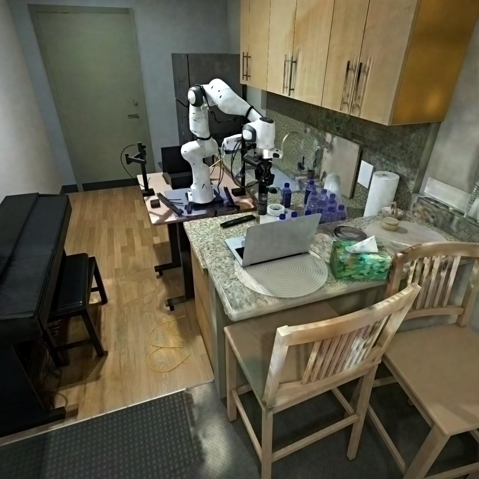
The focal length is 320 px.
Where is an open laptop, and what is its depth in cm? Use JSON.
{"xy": [303, 229], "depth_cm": 126.1}
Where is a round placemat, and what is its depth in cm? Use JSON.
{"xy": [280, 284], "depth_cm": 120.1}
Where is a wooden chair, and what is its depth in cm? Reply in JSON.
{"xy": [441, 361], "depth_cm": 126.0}
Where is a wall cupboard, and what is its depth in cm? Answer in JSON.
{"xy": [351, 17], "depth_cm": 152.4}
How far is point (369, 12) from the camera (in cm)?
141.8
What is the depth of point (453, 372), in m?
1.220
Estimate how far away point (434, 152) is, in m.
1.596
